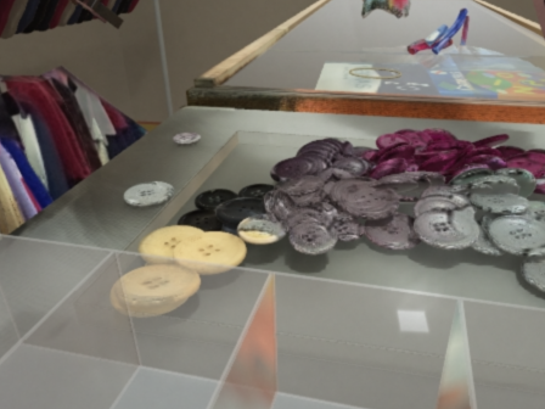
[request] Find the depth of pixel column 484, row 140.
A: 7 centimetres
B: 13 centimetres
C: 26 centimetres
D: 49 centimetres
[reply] C: 26 centimetres
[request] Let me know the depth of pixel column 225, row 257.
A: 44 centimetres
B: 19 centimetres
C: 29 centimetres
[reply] B: 19 centimetres
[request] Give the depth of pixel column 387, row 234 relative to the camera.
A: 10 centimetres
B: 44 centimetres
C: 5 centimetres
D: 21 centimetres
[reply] D: 21 centimetres
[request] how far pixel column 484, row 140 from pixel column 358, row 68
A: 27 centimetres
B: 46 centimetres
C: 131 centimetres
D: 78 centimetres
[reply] A: 27 centimetres
